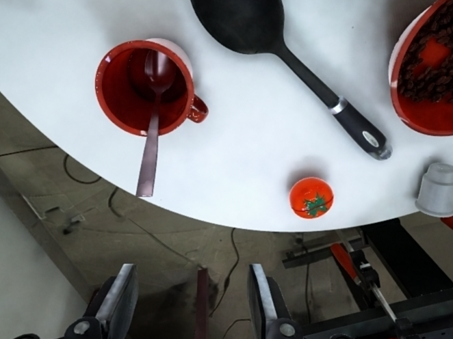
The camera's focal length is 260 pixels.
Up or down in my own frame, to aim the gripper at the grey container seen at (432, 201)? down
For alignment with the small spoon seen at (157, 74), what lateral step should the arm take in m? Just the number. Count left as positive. 0.049
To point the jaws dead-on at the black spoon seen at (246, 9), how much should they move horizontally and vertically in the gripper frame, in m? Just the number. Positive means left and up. (-0.050, 0.191)
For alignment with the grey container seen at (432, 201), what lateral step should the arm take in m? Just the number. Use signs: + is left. -0.324
